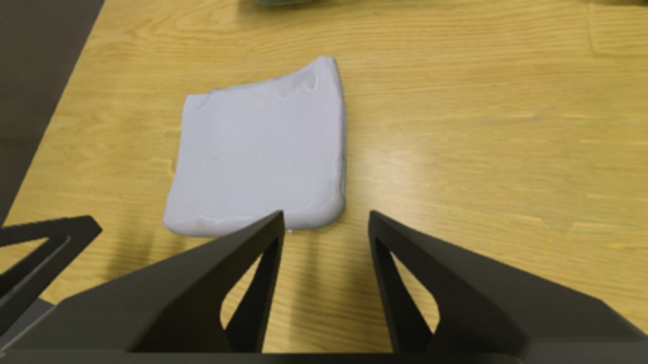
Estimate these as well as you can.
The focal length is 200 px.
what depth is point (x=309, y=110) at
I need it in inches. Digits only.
7.1
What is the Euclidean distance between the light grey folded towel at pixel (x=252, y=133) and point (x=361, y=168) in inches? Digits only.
4.5
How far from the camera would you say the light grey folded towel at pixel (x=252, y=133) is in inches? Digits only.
7.8
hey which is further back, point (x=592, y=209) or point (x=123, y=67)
point (x=123, y=67)
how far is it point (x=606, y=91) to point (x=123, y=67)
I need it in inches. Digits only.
23.5
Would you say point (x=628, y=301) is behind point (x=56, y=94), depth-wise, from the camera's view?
no
